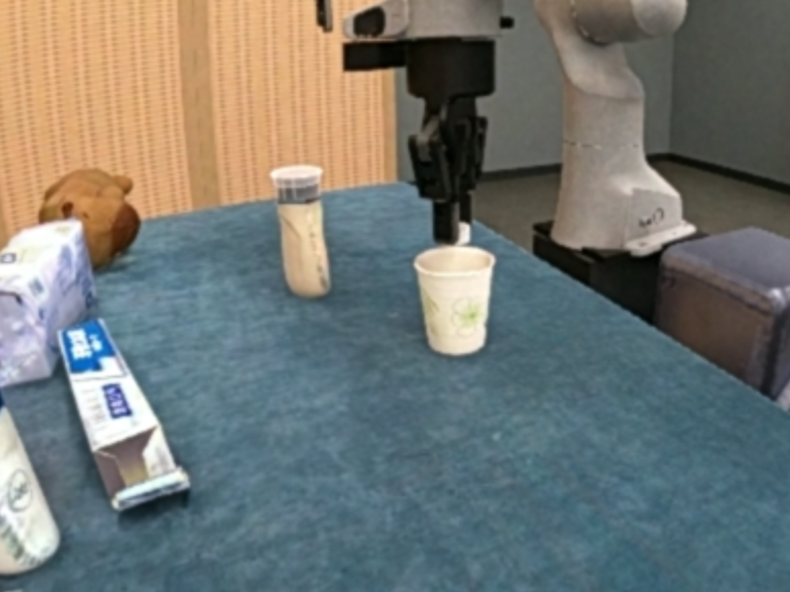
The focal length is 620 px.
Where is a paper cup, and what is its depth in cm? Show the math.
Position in the image: (452, 327)
Edges: (423, 301), (487, 301)
Apparent span = 487 - 423 = 64 px
True span: about 5.8 cm
Distance = focal length * true span / apparent span = 620 * 5.8 / 64 = 56.2 cm
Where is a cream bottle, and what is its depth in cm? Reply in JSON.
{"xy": [301, 262], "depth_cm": 67.5}
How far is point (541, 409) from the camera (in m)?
0.48
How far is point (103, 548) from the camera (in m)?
0.32
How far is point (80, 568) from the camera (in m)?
0.30
